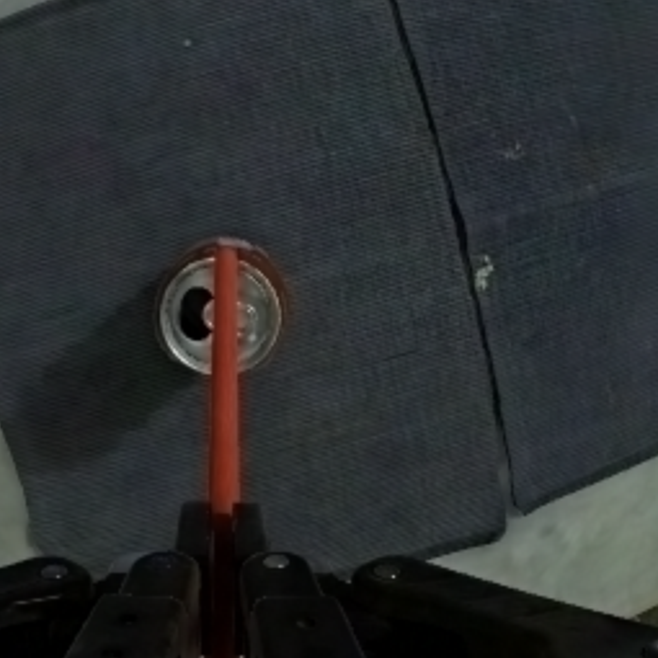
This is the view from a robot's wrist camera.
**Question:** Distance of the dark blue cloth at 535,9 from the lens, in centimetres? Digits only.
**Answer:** 40.5

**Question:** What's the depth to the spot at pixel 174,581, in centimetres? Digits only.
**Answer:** 9.6

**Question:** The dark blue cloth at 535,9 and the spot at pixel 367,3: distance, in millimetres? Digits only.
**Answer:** 122

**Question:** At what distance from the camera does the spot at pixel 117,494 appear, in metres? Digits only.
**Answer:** 0.422

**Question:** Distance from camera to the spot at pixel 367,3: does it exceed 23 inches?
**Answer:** Nope.

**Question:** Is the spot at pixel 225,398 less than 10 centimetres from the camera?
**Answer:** Nope.

